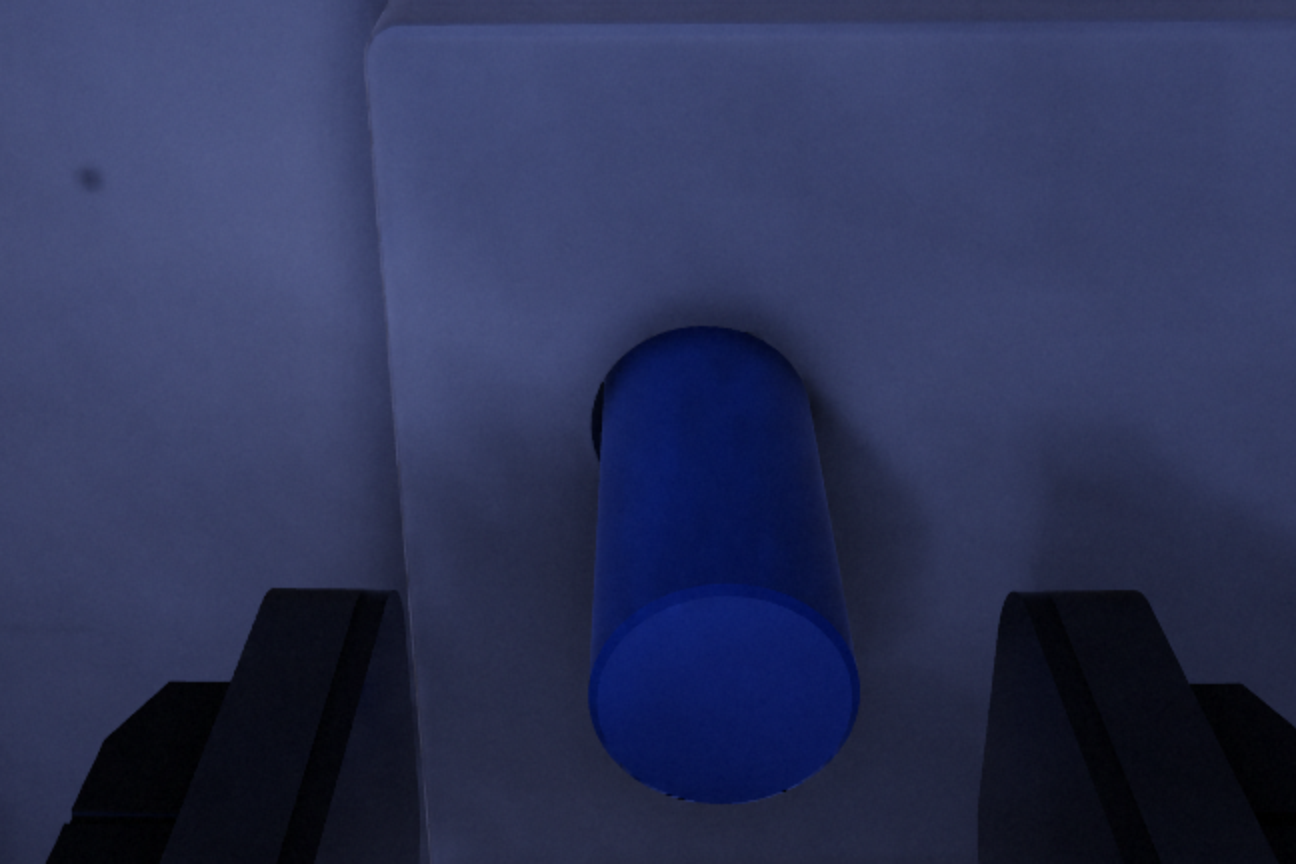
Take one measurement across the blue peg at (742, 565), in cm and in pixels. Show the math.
Real span ≈ 1.5 cm
Endpoints: (594, 565), (837, 565)
Apparent span = 837 − 594 = 243 px
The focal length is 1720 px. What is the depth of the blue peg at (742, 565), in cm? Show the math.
Depth = focal length × real span ÷ apparent span = 1720 × 1.5 ÷ 243 = 10.6 cm
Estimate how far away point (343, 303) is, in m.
0.143
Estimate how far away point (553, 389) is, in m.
0.131
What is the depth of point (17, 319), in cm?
14.3
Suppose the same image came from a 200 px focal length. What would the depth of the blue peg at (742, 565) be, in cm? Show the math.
Depth = focal length × real span ÷ apparent span = 200 × 1.5 ÷ 243 = 1.2 cm
